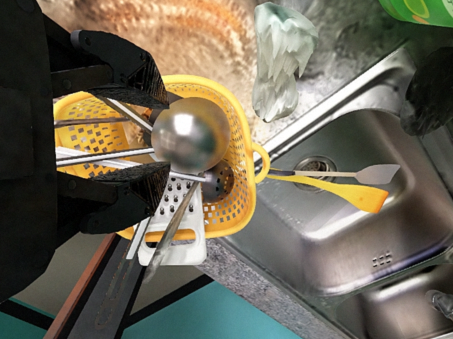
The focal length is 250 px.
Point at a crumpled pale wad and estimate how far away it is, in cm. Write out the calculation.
Position in the image: (272, 94)
Endpoints: (283, 117), (286, 7)
Size in pixels = √((286 - 283)² + (117 - 7)²) = 110 px
True size ≈ 13.0 cm
Depth = focal length × true size / size in pixels = 250 × 13.0 / 110 = 29.5 cm
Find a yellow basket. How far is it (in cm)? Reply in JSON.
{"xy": [240, 219], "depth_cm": 35.7}
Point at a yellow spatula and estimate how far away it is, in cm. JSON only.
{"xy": [366, 201], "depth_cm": 62.7}
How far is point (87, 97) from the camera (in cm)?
25.9
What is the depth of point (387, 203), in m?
0.64
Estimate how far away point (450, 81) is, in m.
0.31
